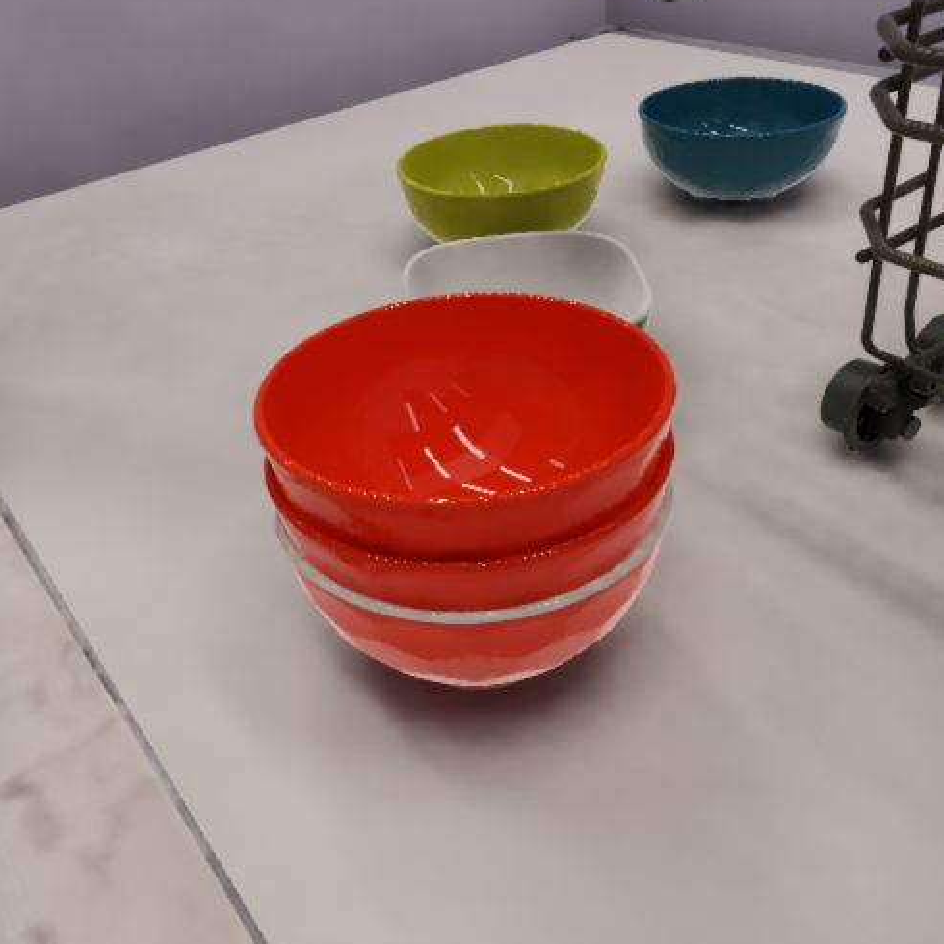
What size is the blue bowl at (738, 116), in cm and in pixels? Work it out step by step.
True size ≈ 10.3 cm
Edges: (643, 141), (836, 141)
Apparent size = 836 - 643 = 193 px
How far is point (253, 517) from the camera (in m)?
0.39
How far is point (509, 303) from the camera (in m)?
0.32
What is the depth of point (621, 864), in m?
0.25
